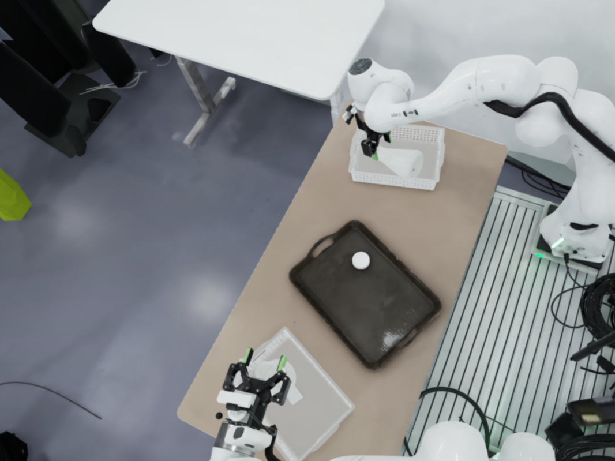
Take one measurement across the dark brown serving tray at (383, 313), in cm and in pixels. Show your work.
Actual size ~ 28.9 cm
Edges: (330, 326), (398, 258)
Size in pixels = sqrt((398 - 330)**2 + (326 - 258)**2) = 96 px
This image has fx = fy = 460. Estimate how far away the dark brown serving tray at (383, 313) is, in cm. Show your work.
Distance from the camera = focal length * actual size / size in pixels = 460 * 28.9 / 96 = 138.5 cm
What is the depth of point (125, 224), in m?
2.586
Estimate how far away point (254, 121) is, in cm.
282.5
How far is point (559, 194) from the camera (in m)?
2.448
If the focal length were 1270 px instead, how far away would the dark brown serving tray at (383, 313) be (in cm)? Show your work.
Distance from the camera = focal length * actual size / size in pixels = 1270 * 28.9 / 96 = 382.3 cm
